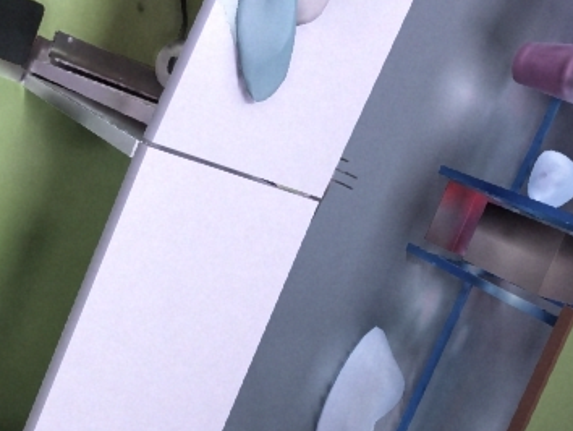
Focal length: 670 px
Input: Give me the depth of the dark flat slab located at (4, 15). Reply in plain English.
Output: Its depth is about 81.7 cm.
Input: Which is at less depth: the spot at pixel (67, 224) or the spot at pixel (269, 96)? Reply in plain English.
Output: That would be the spot at pixel (269, 96).
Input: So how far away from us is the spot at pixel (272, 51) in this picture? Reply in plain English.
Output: The depth is 64.7 cm.
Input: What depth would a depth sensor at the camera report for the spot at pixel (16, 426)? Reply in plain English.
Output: The spot at pixel (16, 426) sits about 107.5 cm away.
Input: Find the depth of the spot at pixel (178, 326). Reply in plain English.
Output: The spot at pixel (178, 326) sits about 73.3 cm away.
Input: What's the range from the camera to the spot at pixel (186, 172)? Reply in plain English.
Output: Approximately 66.6 cm.
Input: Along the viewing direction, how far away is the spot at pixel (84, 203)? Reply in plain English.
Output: Its depth is about 100.6 cm.
